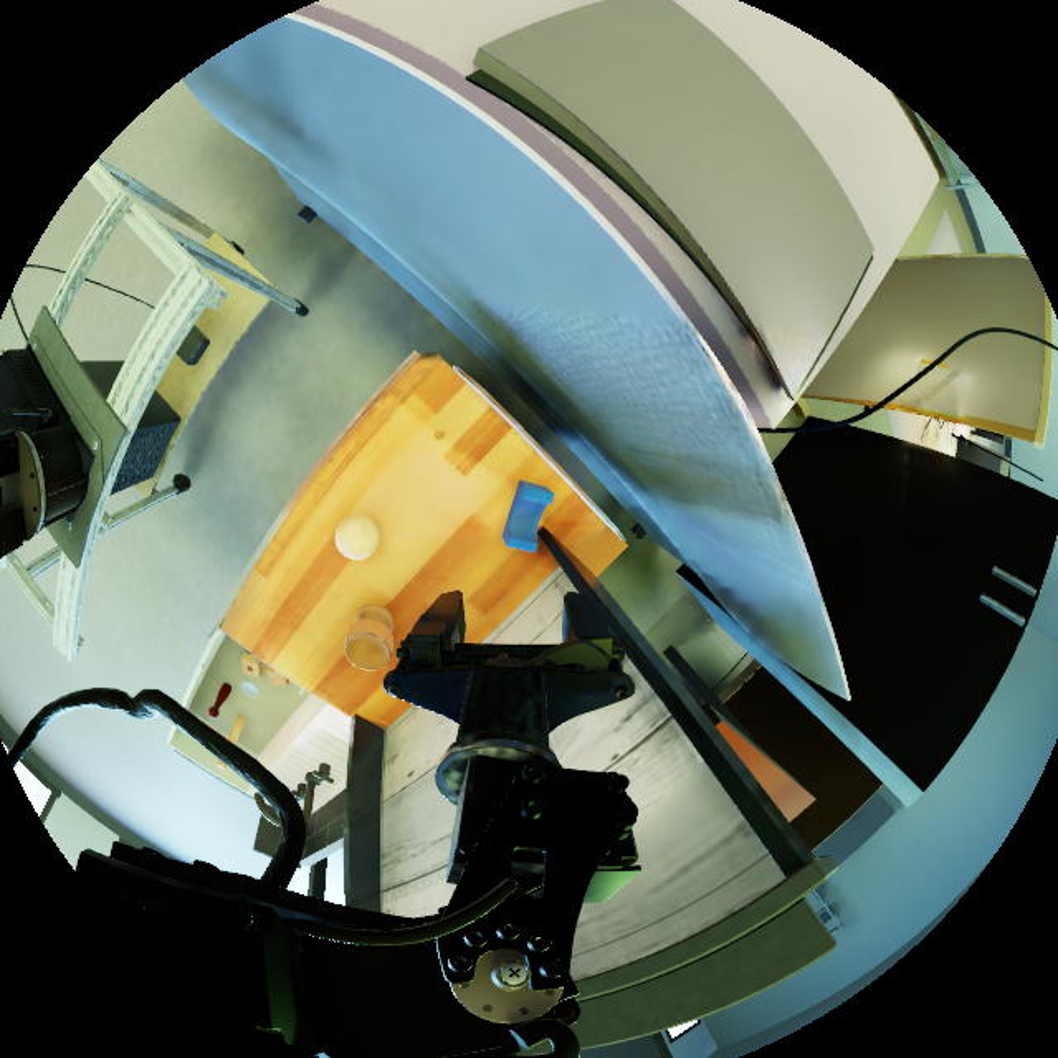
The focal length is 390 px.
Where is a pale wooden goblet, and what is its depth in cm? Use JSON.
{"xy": [371, 625], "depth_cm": 34.4}
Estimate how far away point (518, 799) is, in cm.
7.7
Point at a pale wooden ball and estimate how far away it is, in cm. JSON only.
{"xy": [347, 538], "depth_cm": 31.7}
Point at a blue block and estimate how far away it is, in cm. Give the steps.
Location: (523, 501)
Edge pixels: (517, 548), (537, 484)
Span in the image = √((537 - 517)² + (548 - 484)²) = 67 px
Actual span ≈ 6.3 cm
Depth = focal length × actual span / span in the image = 390 × 6.3 / 67 = 36.7 cm
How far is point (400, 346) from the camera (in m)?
0.770
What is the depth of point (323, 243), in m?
0.638
